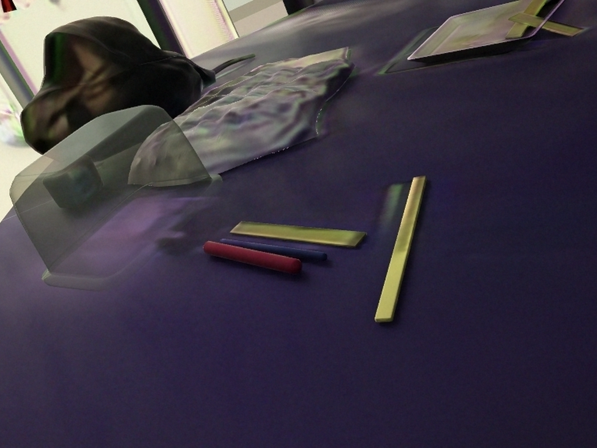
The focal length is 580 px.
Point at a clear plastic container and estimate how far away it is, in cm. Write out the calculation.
Location: (130, 157)
Edges: (39, 254), (183, 133)
Size in the image = √((183 - 39)² + (254 - 133)²) = 188 px
Physical size ≈ 22.2 cm
Depth = focal length × physical size / size in the image = 580 × 22.2 / 188 = 68.5 cm
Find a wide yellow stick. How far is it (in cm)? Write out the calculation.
Location: (569, 29)
Edges: (544, 24), (578, 32)
Size in the image = √((578 - 544)² + (32 - 24)²) = 35 px
Physical size ≈ 4.3 cm
Depth = focal length × physical size / size in the image = 580 × 4.3 / 35 = 71.3 cm
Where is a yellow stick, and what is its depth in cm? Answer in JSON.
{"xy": [386, 307], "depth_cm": 40.9}
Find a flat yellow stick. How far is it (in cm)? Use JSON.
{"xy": [275, 230], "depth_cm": 57.5}
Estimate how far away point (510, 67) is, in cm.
67.2
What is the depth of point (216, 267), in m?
0.568
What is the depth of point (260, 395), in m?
0.395
